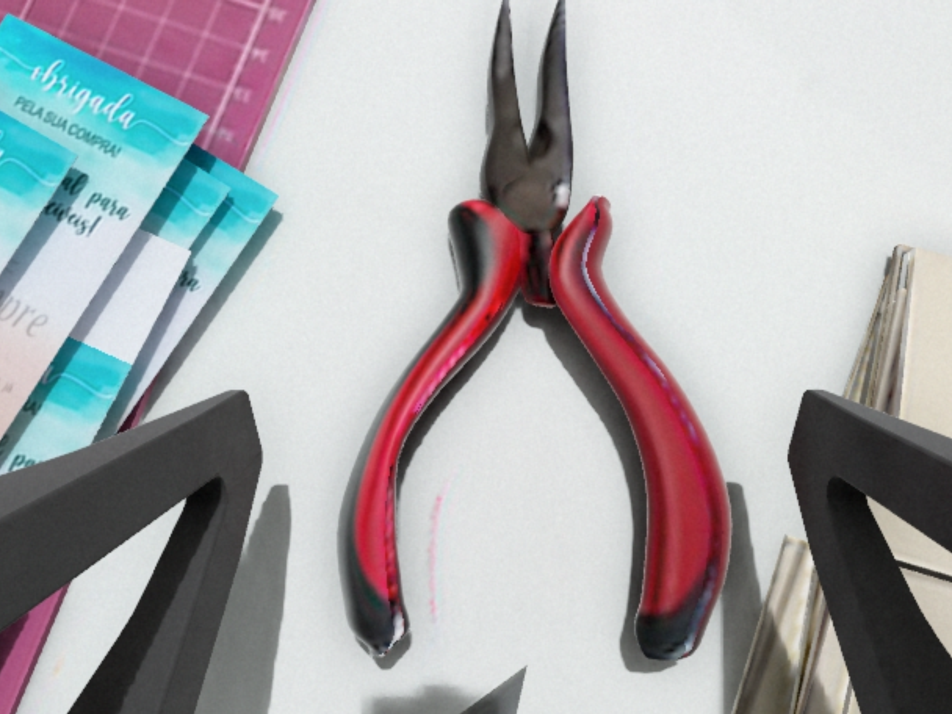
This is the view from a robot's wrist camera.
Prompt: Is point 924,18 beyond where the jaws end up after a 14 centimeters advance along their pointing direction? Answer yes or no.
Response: no

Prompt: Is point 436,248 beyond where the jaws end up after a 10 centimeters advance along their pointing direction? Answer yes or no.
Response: no

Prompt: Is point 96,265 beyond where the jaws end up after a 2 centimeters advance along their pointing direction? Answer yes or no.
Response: yes

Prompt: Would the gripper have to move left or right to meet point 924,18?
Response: right

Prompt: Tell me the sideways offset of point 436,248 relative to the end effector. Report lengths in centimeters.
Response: 1.9 left

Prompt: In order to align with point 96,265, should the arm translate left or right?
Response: left

